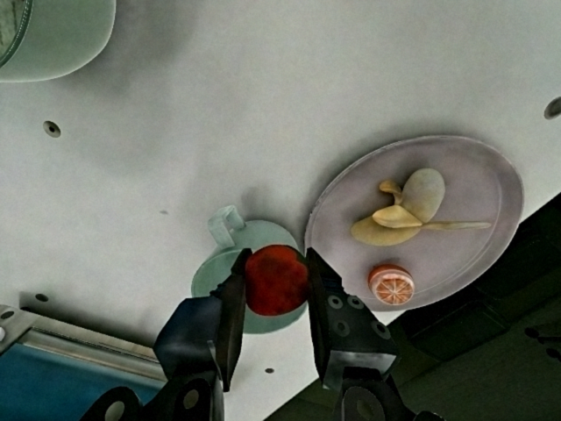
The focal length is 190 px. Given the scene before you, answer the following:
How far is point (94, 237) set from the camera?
268 mm

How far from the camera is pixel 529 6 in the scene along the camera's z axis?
0.543ft

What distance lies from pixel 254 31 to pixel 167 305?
0.400 meters

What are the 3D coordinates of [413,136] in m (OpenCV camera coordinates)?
(0.147, -0.082, 0.211)

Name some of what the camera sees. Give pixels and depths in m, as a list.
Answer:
- halved orange (383, 283): 0.256 m
- peeled banana (419, 188): 0.201 m
- red strawberry (266, 269): 0.103 m

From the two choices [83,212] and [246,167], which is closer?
[246,167]

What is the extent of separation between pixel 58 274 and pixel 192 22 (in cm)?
40.1

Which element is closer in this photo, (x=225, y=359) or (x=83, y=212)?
(x=225, y=359)

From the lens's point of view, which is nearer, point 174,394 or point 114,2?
point 174,394

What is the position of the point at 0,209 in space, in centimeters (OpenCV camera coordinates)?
(-36.6, -0.2, 25.0)

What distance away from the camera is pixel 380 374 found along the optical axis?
72 millimetres

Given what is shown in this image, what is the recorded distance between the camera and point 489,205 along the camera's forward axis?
0.796 feet

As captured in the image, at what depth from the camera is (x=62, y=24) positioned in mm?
112

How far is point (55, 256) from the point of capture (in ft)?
0.929

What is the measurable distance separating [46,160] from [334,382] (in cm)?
35.2

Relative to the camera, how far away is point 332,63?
0.600 feet

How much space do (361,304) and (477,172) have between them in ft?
0.830

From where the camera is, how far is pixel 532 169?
0.227m
